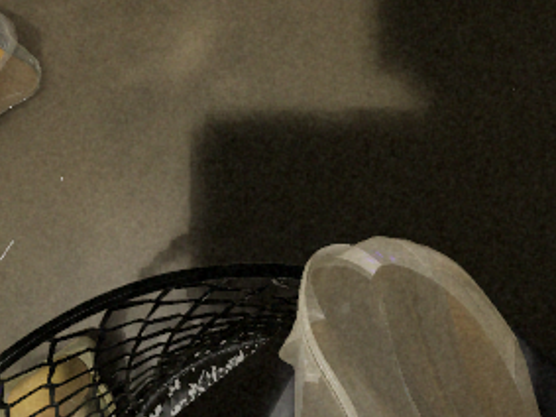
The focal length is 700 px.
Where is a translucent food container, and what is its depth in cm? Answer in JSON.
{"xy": [397, 343], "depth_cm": 8.2}
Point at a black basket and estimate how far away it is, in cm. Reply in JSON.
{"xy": [2, 364], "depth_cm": 14.4}
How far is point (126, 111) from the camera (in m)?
0.258
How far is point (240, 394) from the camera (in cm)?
8.1
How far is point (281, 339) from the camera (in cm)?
10.2
